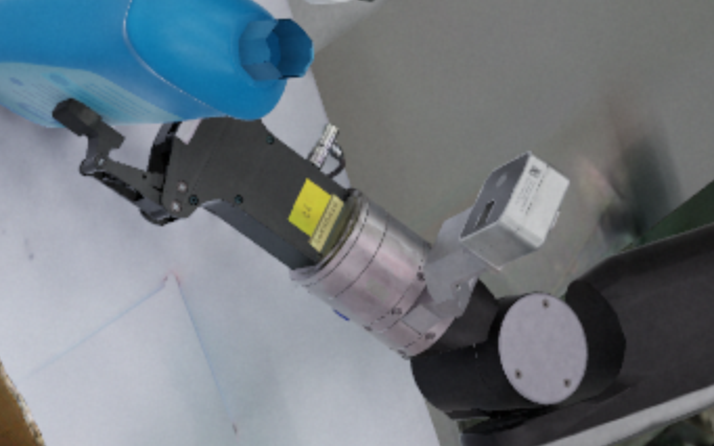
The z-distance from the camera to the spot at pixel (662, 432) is 94.7 inches.
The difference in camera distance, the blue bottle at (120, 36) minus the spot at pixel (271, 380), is -9.8 inches.
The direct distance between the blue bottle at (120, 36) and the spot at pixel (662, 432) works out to 67.5 inches.
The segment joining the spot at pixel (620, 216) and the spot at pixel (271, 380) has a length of 55.1 inches.
